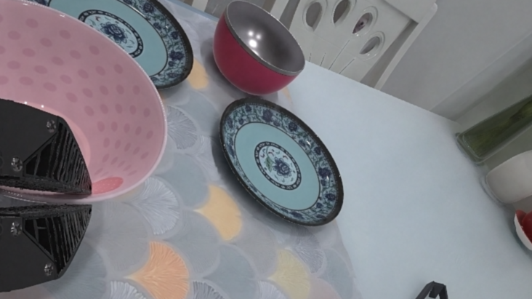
* **end effector approach offset of the red bowl near (274, 62):** 0.360 metres
* **the red bowl near (274, 62) lateral position vs fingertips:** 0.101 metres right
* **jaw tip to the turquoise floral plate near (284, 154) distance:** 0.323 metres
* **fingers-to-red bowl near (274, 62) vertical offset, gripper frame:** 0.198 metres up
